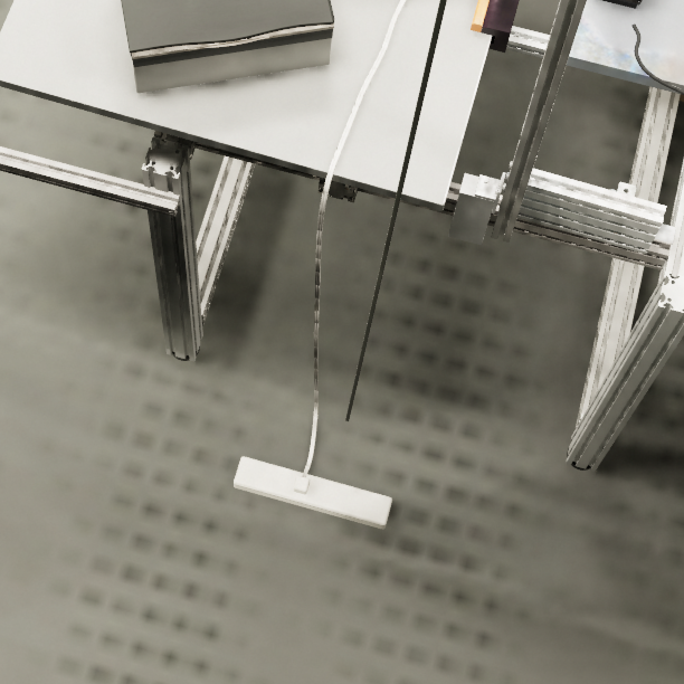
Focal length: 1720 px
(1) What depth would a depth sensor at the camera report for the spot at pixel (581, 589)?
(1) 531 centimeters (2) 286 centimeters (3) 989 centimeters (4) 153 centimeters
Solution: (2)
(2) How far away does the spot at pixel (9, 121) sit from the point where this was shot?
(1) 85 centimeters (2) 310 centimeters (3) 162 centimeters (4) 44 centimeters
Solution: (2)
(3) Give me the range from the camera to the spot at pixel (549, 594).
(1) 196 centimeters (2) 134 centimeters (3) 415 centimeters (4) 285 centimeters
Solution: (4)
